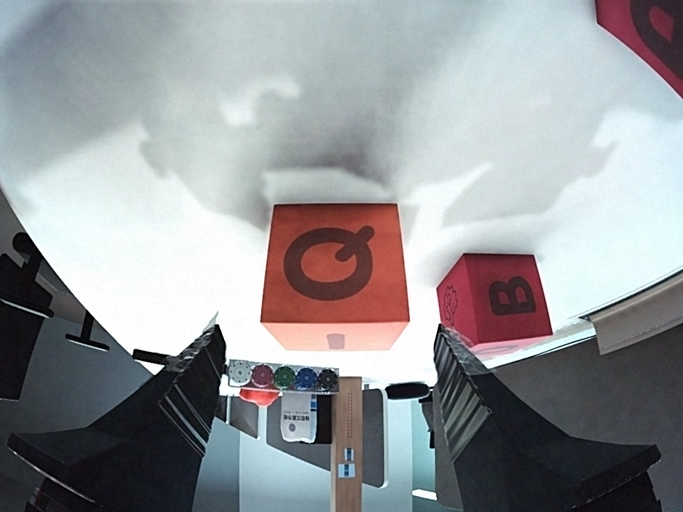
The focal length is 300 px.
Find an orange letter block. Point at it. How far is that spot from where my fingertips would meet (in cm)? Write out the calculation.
Where the fingertips would meet: at (326, 340), depth ≈ 10.6 cm
Orange letter block: at (309, 291), depth ≈ 10.2 cm
Forward = object depth - fingertip depth = 10.2 - 10.6 = -0.4 cm
Right of the fingertips ≈ -0.5 cm
Down from the fingertips ≈ -1.8 cm
Distance = √(forward² + right² + down²) = √((-0.4)² + (-0.5)² + (-1.8)²) = 1.9 cm
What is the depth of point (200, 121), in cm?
8.2
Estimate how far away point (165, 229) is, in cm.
13.4
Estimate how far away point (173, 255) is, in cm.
15.9
